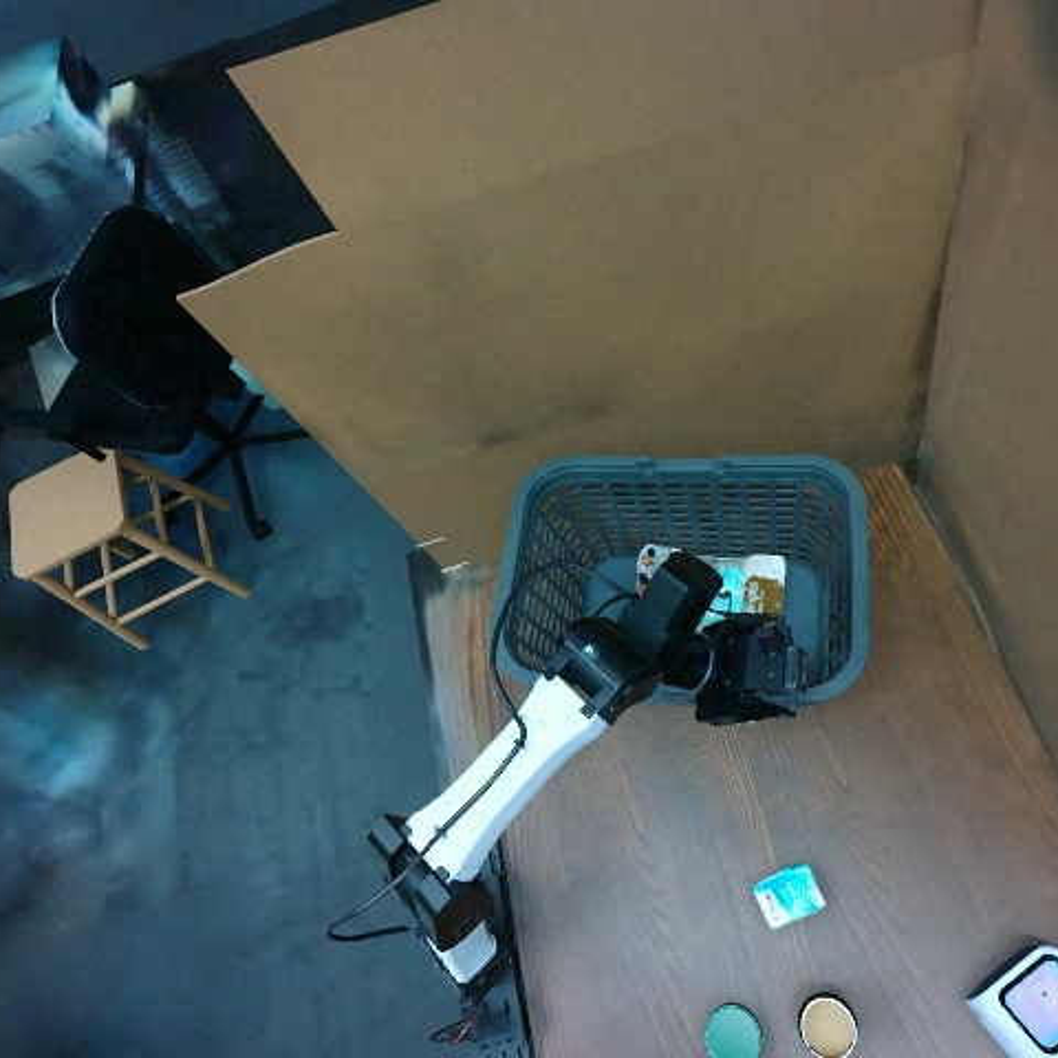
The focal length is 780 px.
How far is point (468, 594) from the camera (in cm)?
127.6
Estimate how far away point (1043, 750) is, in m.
1.009
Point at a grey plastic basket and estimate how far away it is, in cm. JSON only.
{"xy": [810, 611], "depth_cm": 112.1}
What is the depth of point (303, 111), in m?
0.593
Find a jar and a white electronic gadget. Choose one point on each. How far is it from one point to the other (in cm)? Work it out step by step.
Jar: pixel (832, 1028), depth ≈ 87.7 cm
White electronic gadget: pixel (1048, 1019), depth ≈ 85.6 cm
Offset across the image ≈ 23.4 cm
Depth offset = 87.7 - 85.6 = 2.1 cm
Distance = √(offset across the image² + depth offset²) = √(23.4² + 2.1²) = 23.5 cm
